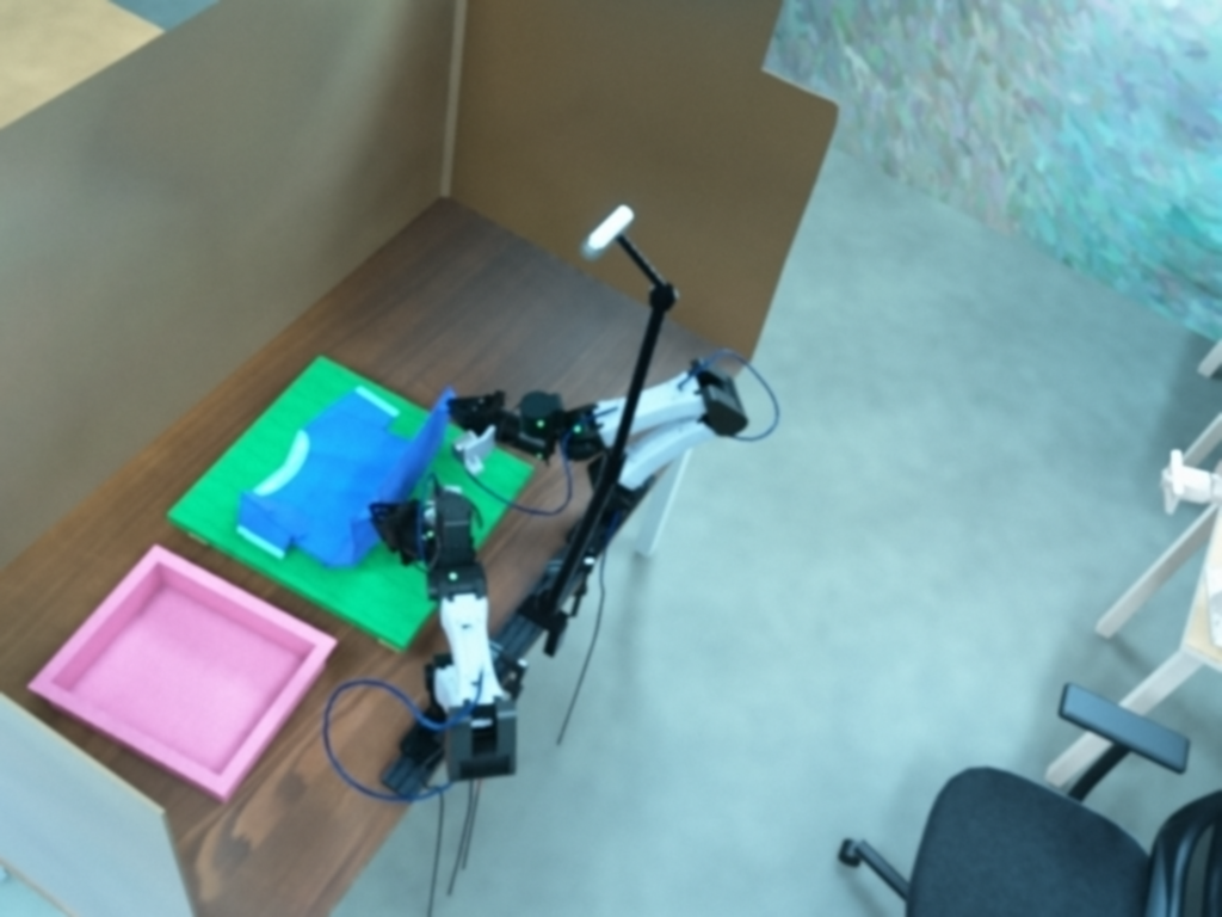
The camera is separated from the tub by 1.99 m.
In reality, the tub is 0.36 m wide.
